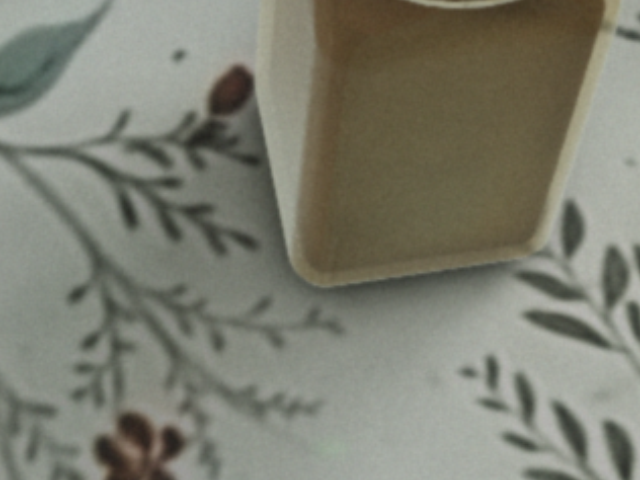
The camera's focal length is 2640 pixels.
Between the spot at pixel x=420, y=444 and the spot at pixel x=424, y=341, what's the distance, in mm?
=> 18mm
What depth would a depth sensor at the camera report for the spot at pixel x=535, y=468?
1. 412mm
2. 614mm
=> 1
What's the depth of the spot at pixel x=84, y=181 in this frame?
1. 428mm
2. 149mm
3. 88mm
4. 253mm
=> 1
How far is the spot at pixel x=237, y=47 from me, looking through this camera?
1. 282mm
2. 688mm
3. 440mm
=> 3
Now find how far the spot at pixel x=237, y=47 is from the spot at pixel x=535, y=468.
1. 52mm
2. 87mm
=> 2
What distance separates the spot at pixel x=582, y=193 from the camera?
1. 432mm
2. 678mm
3. 1063mm
=> 1
The spot at pixel x=420, y=444 is how far from the camera?
1. 213mm
2. 412mm
=> 2
